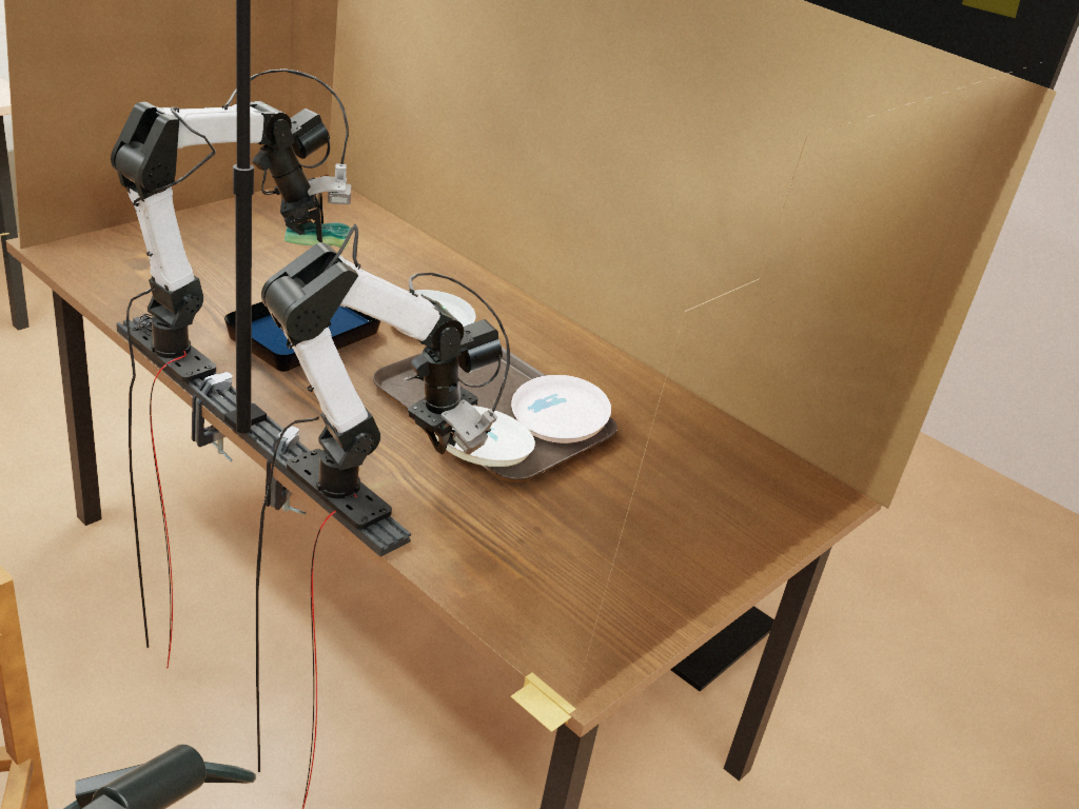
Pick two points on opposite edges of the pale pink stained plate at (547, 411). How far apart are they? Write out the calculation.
Actual size ≈ 18.4 cm
Opposite edges: (512, 409), (610, 409)
Size in the image = 610 - 512 = 98 px
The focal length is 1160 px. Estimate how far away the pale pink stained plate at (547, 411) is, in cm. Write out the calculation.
Depth = focal length * actual size / size in the image = 1160 * 18.4 / 98 = 217.8 cm
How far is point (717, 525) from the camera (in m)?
1.97
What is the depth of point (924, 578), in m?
3.14
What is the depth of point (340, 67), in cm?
277.0
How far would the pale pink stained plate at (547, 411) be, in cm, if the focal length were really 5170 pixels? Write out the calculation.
Depth = focal length * actual size / size in the image = 5170 * 18.4 / 98 = 970.7 cm
